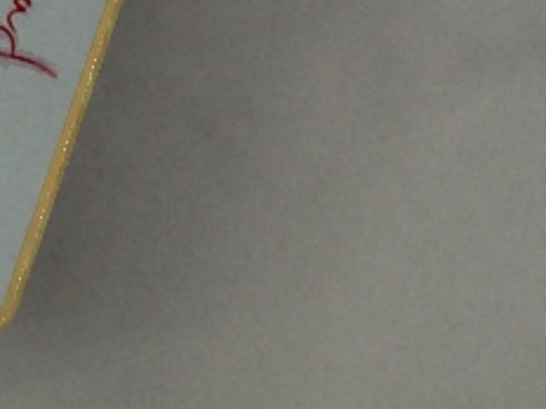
How far is the spot at (445,212) away from the spot at (50,306) in meters?
0.22 metres.
How far is the spot at (293,320) away from the spot at (478,137) in meters?
0.15 metres.
How far is the spot at (107,370) away from the spot at (490,95) in meters?
0.26 metres.
